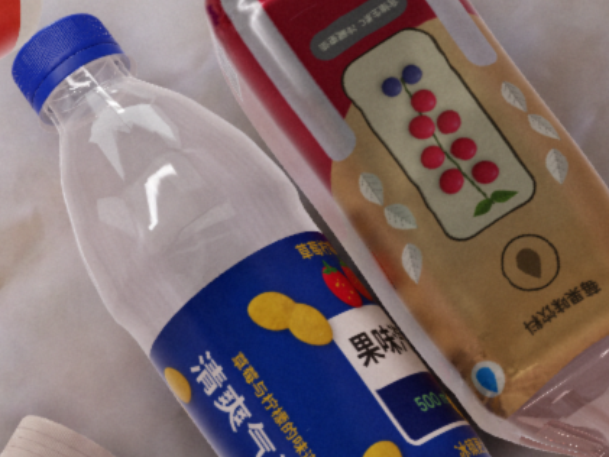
<question>Camera-to-spot at <511, 373> range in centimetres?</question>
<answer>about 45.1 cm</answer>
<question>What is the true 3D distance from the spot at <512, 363> to the spot at <305, 363> in centimetres?</question>
<answer>about 5.1 cm</answer>
<question>Give me the range from the camera to the red gold plastic bottle near <453, 185>. In centimetres, please.</question>
<answer>about 46.2 cm</answer>
<question>Less than 70 cm between the lens and the spot at <305, 363>? Yes or no?</question>
<answer>yes</answer>
<question>From this vantage point, how far off is the spot at <512, 363> in centimetres?</question>
<answer>about 45.1 cm</answer>
<question>How far would I have to move to get from the red gold plastic bottle near <453, 185> to the spot at <511, 373> in a straight line in centimetres?</question>
<answer>about 5.0 cm</answer>
<question>Is the spot at <441, 148> more than 30 cm from where the picture was taken? Yes or no?</question>
<answer>yes</answer>
